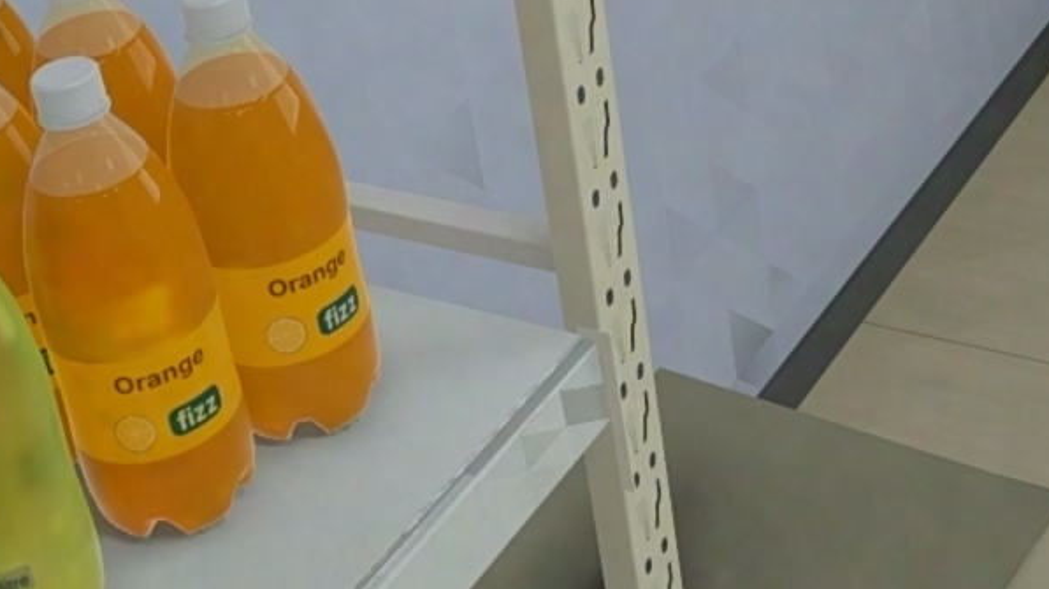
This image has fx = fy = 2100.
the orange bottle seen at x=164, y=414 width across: 8 cm
